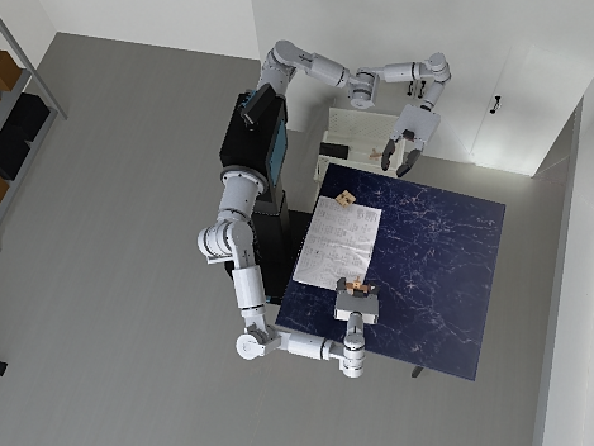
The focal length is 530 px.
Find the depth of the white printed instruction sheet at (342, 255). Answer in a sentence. I'd estimate 2.24 meters.
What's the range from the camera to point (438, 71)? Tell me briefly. Close to 2.08 meters.
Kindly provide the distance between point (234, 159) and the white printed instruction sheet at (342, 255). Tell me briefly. Straight line: 0.65 meters.
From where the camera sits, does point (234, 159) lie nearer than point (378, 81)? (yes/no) Yes
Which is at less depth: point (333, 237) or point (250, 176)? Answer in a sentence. Point (250, 176) is closest.
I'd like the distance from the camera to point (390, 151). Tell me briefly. 2.12 meters or so.
